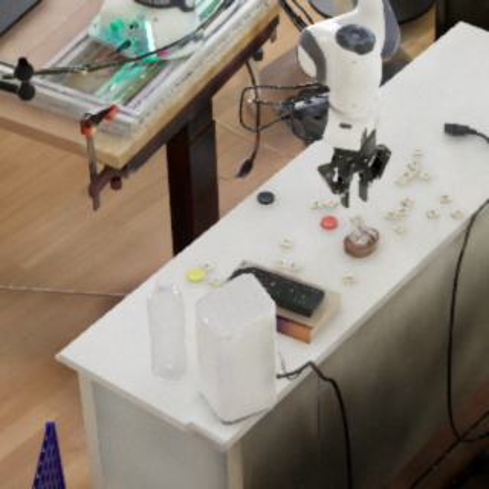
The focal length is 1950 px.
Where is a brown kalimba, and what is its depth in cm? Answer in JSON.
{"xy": [355, 248], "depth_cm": 341.2}
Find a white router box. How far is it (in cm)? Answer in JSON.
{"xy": [243, 321], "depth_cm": 302.0}
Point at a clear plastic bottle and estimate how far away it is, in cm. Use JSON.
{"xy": [165, 317], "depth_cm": 312.1}
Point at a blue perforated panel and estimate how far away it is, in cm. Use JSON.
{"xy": [54, 469], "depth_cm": 371.9}
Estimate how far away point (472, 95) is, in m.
3.757
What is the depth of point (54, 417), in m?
4.054
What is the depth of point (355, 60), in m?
3.229
